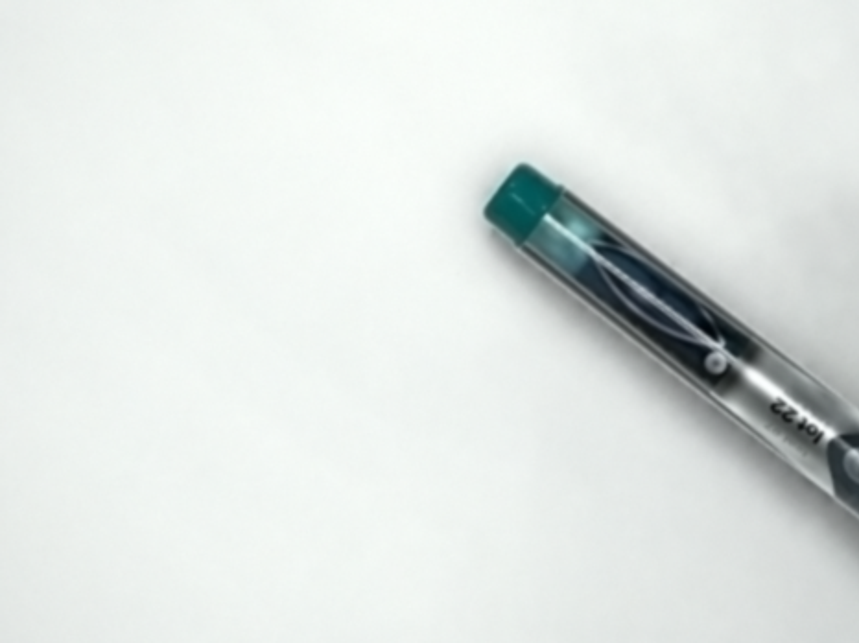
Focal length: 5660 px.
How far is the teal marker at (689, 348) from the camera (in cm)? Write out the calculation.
Physical span ≈ 1.6 cm
Endpoints: (672, 372), (723, 305)
Span in the image = √((723 − 672)² + (372 − 305)²) = 84 px
Depth = focal length × physical span / span in the image = 5660 × 1.6 / 84 = 107.8 cm
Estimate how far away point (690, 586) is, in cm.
109.1
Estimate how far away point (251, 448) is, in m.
1.079
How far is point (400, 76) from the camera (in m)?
1.094
